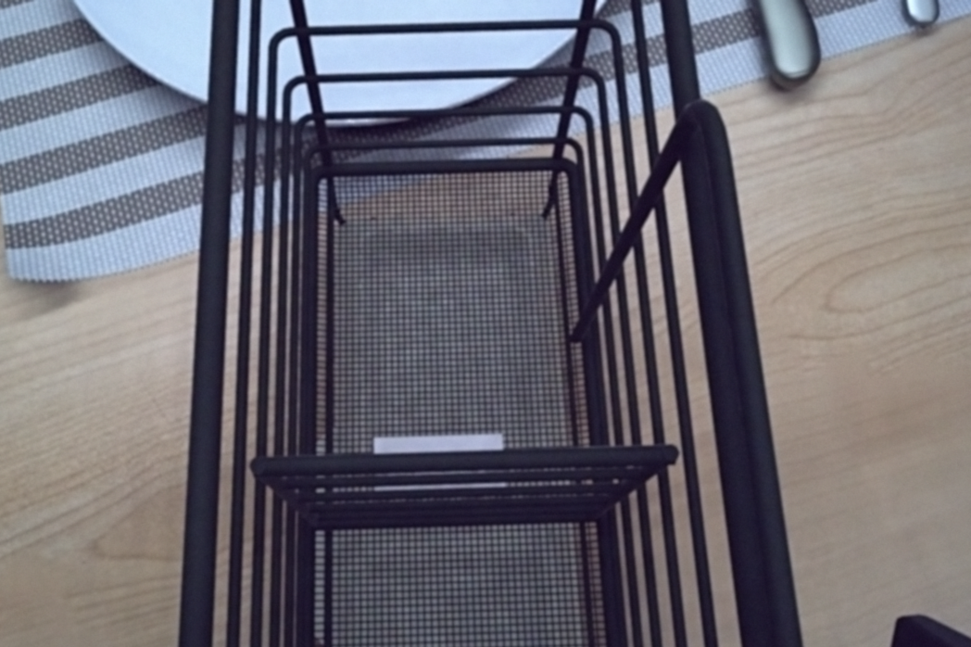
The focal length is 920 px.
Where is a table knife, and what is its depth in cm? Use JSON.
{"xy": [792, 52], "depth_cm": 29.4}
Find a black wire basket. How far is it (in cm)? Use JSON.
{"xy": [389, 493], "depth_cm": 18.7}
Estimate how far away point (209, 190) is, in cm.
14.4
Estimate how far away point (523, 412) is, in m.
0.260
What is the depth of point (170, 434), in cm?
26.7
